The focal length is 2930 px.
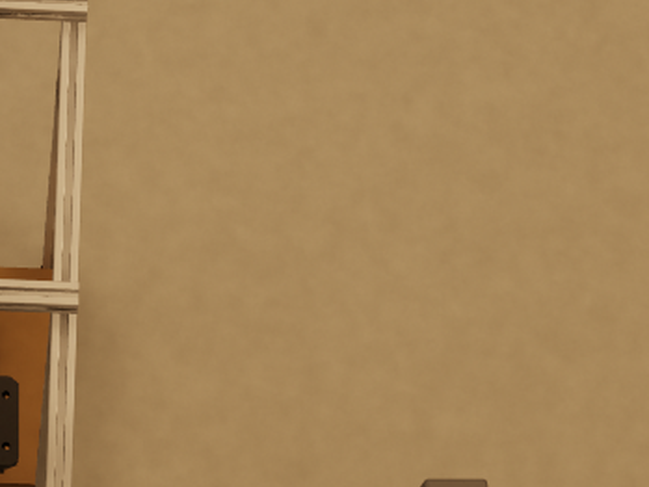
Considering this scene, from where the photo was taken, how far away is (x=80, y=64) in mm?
2348

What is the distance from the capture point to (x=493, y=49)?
10.192ft

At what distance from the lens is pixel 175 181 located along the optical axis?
9.863 ft

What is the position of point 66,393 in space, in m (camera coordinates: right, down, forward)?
(-0.198, 0.115, 2.242)

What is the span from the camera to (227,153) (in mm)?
3025

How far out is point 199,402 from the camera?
2919mm

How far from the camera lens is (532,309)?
2999mm

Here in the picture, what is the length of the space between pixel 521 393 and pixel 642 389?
0.407 ft

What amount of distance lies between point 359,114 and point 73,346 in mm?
862

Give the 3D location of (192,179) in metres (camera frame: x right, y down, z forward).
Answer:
(-0.136, -0.066, 3.009)

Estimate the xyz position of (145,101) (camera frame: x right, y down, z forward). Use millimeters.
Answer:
(-185, -148, 3036)

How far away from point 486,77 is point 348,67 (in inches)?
5.75

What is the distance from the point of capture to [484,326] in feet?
9.80

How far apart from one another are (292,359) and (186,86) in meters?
0.32

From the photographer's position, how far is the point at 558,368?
297.8 centimetres

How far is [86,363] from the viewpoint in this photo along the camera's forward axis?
2.92 meters

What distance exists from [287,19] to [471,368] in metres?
0.43
